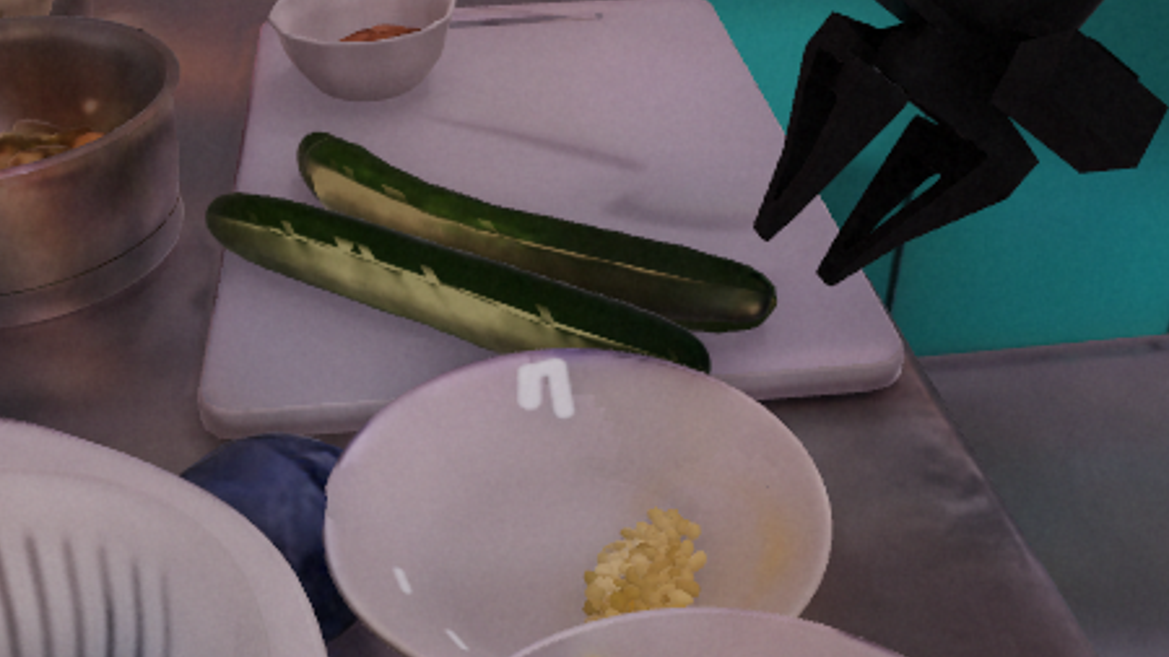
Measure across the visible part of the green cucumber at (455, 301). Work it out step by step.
Physical size ~ 3.9 cm
Edge pixels: (445, 332), (471, 252)
Size in pixels = sqrt((471 - 445)**2 + (332 - 252)**2) = 84 px
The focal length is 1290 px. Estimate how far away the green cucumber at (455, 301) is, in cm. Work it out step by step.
Distance = focal length * physical size / size in pixels = 1290 * 3.9 / 84 = 59.9 cm
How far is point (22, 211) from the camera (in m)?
0.599
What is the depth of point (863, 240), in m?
0.502
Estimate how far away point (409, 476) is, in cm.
50.5
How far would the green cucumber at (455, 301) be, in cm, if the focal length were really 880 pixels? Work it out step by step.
Distance = focal length * physical size / size in pixels = 880 * 3.9 / 84 = 40.9 cm
